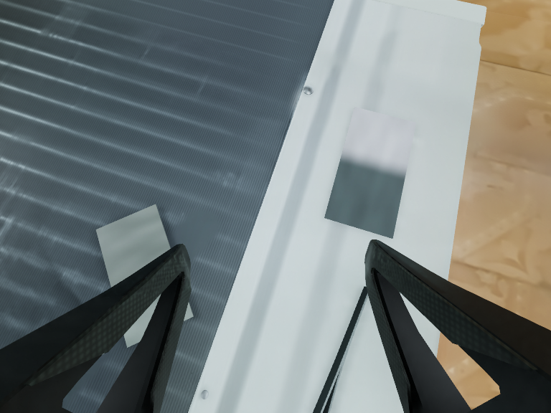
**What's the camera's distance to the long thin strips near (331, 382) in inches?**
Around 5.5 in.

**what is distance between the long thin strips near (331, 382) and the flat rectangular plate near (367, 186)
Answer in inches.**
5.6 in or so.

**Q: distance between the point at (173, 343) and the point at (313, 193) in inches?**
I'd say 5.2 in.

**What's the range from the camera to the point at (400, 83) in inches?**
Roughly 7.6 in from the viewpoint.

**How far from the camera would you say the flat rectangular plate near (367, 186) is in inches?**
It's 6.7 in away.

